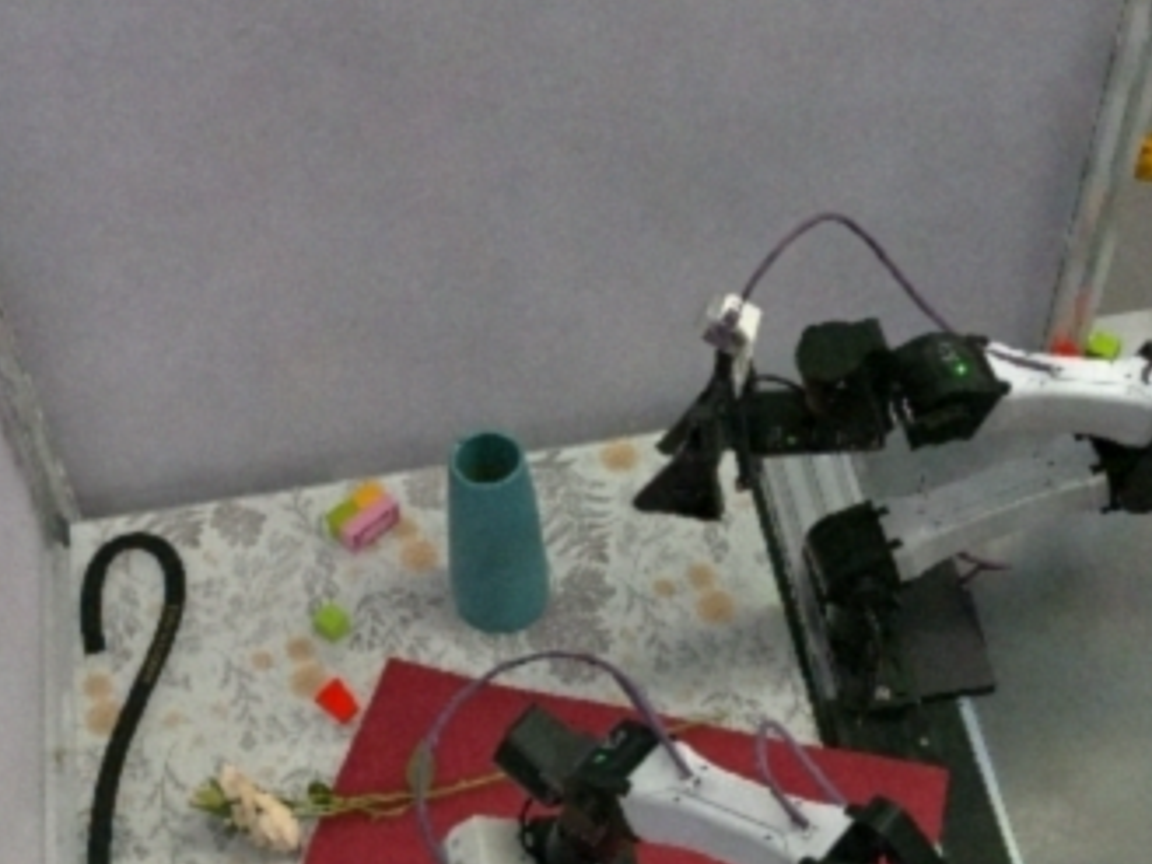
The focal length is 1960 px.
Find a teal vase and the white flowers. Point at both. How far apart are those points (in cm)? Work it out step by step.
Teal vase: pixel (481, 568), depth ~ 185.1 cm
White flowers: pixel (232, 802), depth ~ 177.6 cm
Difference across the image ~ 31.3 cm
Depth difference = 185.1 - 177.6 = 7.5 cm
Distance = sqrt(difference across the image**2 + depth difference**2) = sqrt(31.3**2 + 7.5**2) = 32.2 cm
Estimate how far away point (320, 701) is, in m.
1.900
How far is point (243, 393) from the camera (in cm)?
198.7
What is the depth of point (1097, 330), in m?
2.087
